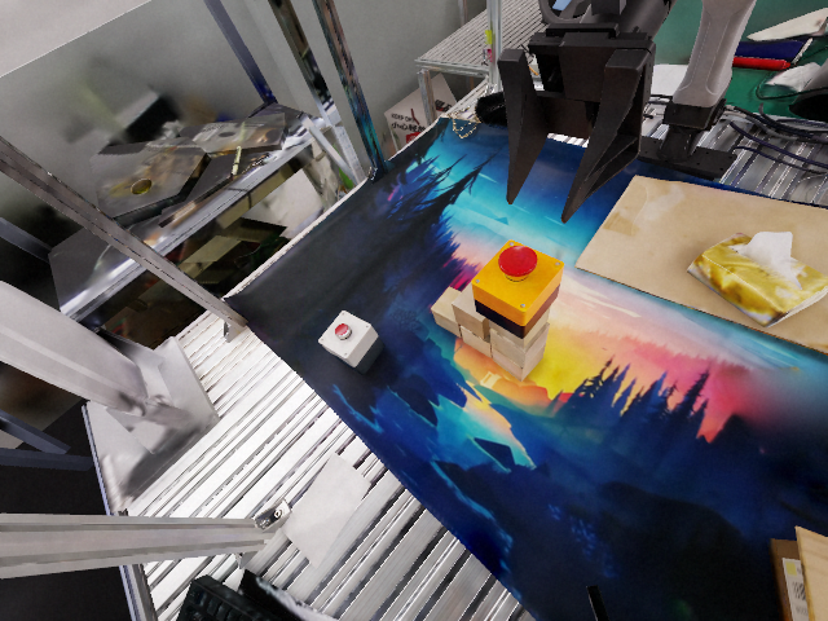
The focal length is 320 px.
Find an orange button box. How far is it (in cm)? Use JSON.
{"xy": [528, 281], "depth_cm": 34.8}
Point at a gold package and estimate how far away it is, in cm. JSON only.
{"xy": [725, 265], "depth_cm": 49.0}
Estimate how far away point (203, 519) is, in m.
0.40
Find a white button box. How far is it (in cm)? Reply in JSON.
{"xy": [352, 335], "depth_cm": 56.0}
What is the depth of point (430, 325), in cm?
63.0
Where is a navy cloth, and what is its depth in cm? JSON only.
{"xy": [776, 49], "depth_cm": 86.2}
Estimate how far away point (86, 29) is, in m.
1.20
